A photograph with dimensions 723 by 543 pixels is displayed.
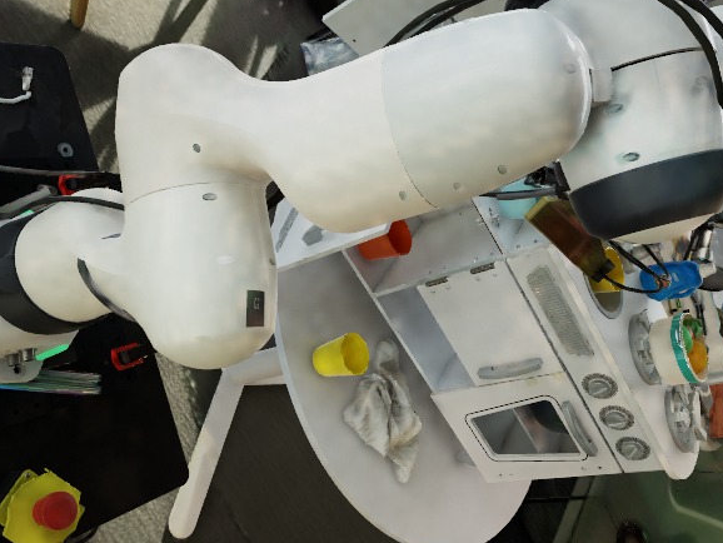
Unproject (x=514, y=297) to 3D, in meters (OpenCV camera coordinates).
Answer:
(0.259, 0.044, 1.253)

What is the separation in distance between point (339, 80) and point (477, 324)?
906mm

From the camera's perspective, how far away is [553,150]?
443 millimetres

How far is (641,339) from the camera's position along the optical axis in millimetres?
1286

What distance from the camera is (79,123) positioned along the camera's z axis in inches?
38.14

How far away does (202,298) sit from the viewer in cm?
51.3

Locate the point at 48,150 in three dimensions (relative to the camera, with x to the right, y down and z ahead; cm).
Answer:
(-39.8, -15.3, 92.2)

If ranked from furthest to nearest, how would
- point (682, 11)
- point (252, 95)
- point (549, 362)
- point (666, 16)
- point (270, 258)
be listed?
point (549, 362) > point (270, 258) > point (252, 95) > point (666, 16) > point (682, 11)

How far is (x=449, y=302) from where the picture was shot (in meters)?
1.320

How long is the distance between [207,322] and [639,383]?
0.997 m

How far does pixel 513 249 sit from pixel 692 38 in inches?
30.12

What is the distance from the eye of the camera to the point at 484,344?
1340mm

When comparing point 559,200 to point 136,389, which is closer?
point 136,389

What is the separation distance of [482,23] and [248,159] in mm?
179

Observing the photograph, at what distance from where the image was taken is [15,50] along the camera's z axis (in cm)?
92.3

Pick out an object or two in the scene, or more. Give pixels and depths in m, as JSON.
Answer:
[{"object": "stop button", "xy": [20, 503], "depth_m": 0.730}, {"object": "white cloth", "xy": [373, 404], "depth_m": 1.362}]

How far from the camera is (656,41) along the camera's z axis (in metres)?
0.460

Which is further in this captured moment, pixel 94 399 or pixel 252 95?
pixel 94 399
